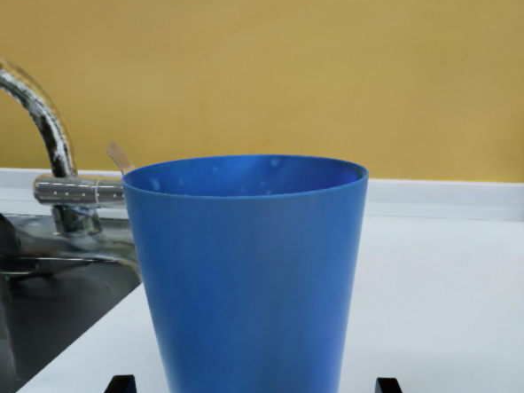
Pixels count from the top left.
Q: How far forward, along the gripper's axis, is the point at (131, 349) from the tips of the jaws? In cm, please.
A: 13.4
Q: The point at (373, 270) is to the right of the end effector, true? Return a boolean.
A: True
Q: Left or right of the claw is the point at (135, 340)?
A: left
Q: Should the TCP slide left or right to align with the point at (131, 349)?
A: left
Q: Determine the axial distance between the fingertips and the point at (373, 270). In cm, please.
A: 28.2
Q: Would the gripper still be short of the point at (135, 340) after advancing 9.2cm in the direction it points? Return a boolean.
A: True
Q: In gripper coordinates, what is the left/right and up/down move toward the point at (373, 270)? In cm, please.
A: 10.2 right, 7.9 down
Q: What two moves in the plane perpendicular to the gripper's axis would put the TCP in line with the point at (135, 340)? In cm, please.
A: 10.0 left, 7.7 down
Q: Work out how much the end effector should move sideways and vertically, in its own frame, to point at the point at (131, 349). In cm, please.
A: 9.9 left, 7.6 down
